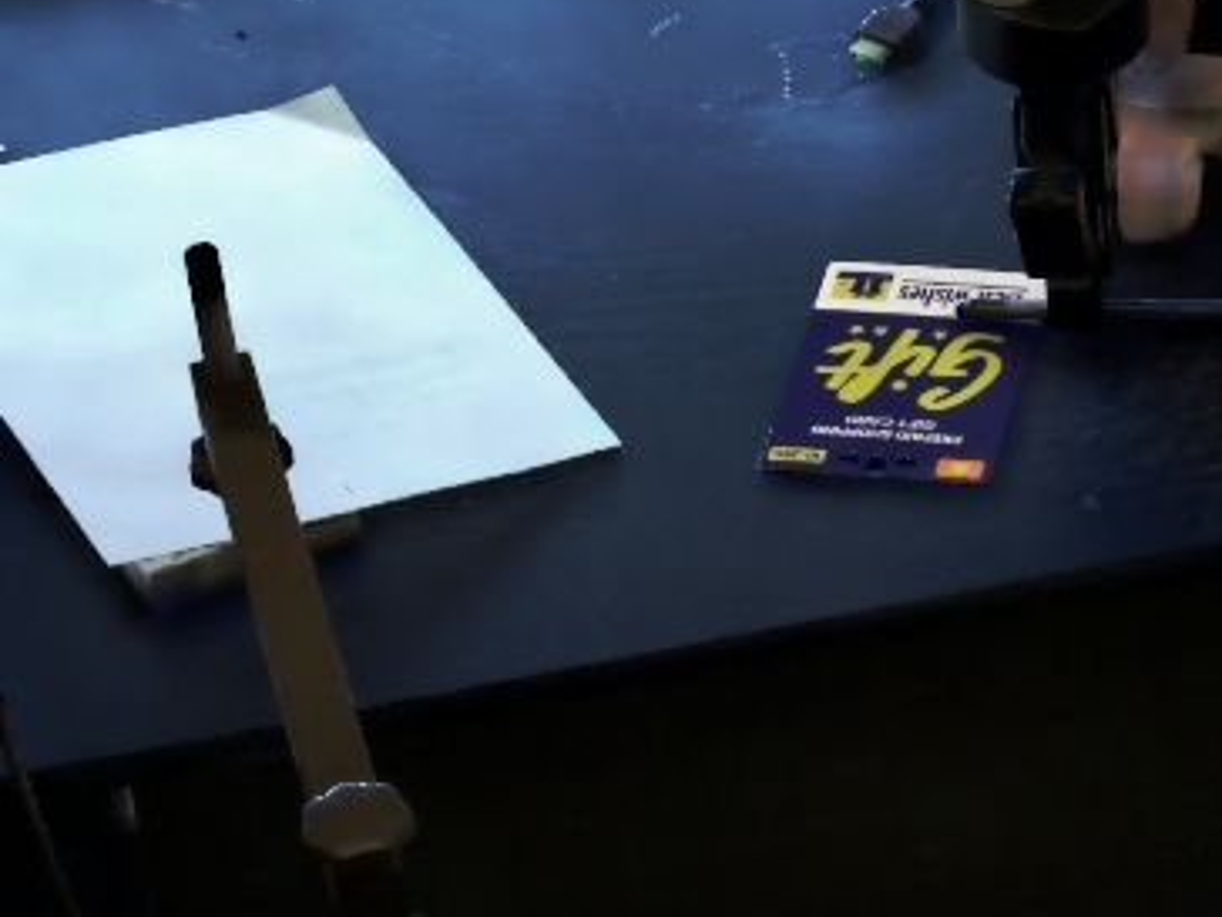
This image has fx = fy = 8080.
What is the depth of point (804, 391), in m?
3.178
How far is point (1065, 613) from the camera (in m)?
4.202
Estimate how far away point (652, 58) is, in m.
3.372
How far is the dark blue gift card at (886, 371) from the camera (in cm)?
322.5
